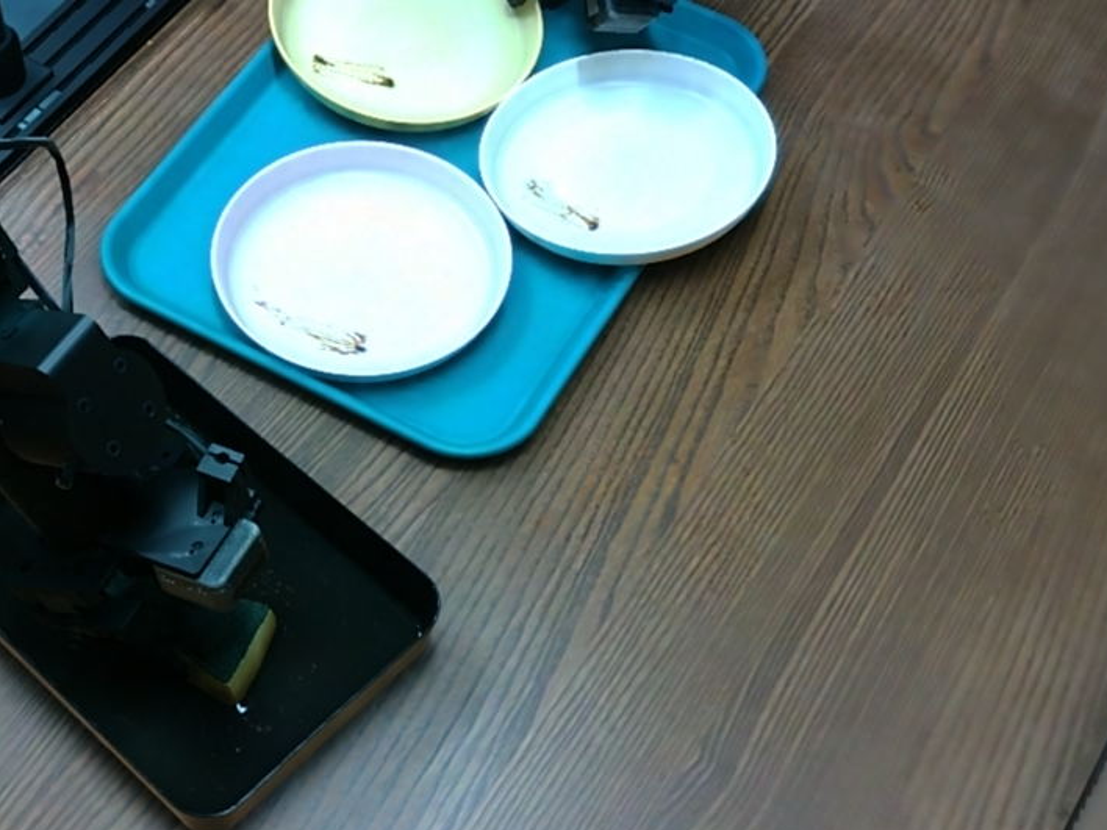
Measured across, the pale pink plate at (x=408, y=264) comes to 18.5cm.
